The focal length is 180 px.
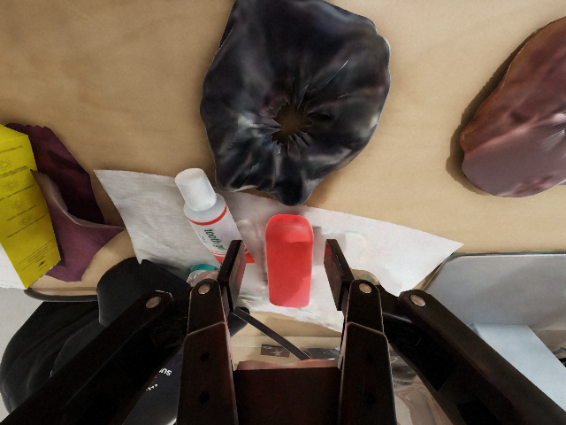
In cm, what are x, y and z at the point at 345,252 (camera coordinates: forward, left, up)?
(16.6, -5.6, -3.6)

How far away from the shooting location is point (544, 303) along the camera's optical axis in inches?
7.94

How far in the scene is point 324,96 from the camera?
8.1 centimetres

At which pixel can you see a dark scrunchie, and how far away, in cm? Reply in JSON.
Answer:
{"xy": [324, 42], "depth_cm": 7.4}

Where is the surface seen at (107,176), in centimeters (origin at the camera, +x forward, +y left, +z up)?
(11.8, 11.3, 2.3)

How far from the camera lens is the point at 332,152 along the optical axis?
0.096 meters

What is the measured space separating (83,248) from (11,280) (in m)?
0.043

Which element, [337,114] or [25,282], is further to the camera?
[25,282]

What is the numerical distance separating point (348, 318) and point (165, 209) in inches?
5.49

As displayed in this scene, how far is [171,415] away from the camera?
0.204m

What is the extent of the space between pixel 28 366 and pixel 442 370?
1.098 feet

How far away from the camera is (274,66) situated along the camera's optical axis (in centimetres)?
7.9

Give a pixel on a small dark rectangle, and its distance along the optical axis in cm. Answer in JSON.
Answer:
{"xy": [265, 350], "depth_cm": 28.8}

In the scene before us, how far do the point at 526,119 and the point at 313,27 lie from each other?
0.104 metres

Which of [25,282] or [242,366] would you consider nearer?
[242,366]

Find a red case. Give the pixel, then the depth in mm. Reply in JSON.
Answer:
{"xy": [284, 253], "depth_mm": 140}

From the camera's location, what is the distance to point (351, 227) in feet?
0.483

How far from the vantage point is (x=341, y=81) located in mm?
77

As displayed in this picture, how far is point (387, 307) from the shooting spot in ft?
0.247

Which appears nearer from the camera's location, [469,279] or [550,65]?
[550,65]
